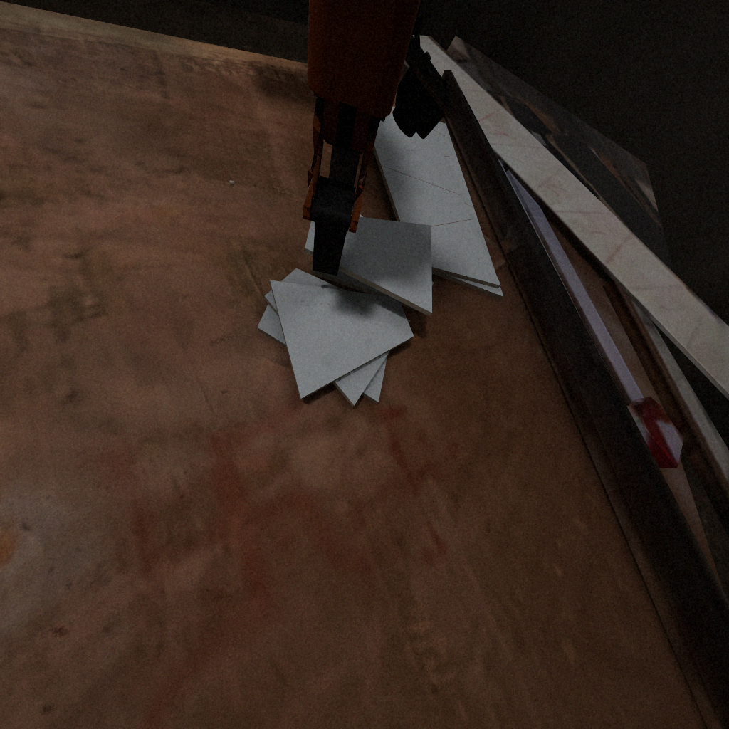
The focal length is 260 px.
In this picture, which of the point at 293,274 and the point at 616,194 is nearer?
the point at 293,274

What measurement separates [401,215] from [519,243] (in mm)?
169

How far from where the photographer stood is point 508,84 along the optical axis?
0.661m

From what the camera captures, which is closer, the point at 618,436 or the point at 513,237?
the point at 618,436

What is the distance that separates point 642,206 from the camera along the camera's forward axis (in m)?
0.639

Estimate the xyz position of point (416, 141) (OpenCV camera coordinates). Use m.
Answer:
(0.080, -0.343, 0.397)

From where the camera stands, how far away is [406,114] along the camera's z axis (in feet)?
0.462

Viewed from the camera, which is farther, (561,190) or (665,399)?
(561,190)

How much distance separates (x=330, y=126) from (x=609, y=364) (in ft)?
1.445

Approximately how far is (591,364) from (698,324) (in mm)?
332

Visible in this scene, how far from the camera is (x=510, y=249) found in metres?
0.366

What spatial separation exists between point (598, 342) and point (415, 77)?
405 millimetres

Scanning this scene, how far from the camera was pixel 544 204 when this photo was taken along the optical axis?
0.453 meters

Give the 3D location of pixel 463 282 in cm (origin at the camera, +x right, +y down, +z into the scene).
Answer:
(12.5, -10.3, 32.6)

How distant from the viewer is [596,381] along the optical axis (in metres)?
0.292

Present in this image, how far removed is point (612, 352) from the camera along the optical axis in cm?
36.7

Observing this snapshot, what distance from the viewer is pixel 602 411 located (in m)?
0.284
